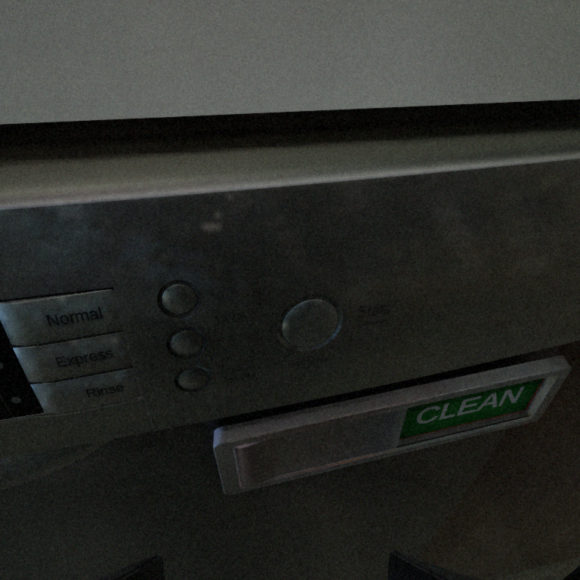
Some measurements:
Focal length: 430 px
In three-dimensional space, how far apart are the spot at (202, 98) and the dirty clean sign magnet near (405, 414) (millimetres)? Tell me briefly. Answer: Around 163mm.
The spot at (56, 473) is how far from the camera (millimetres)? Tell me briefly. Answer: It's roughly 186mm from the lens.
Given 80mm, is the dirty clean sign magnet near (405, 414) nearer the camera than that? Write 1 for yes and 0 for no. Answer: 0
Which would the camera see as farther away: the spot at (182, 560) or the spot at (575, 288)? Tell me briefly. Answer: The spot at (182, 560), I'd say.
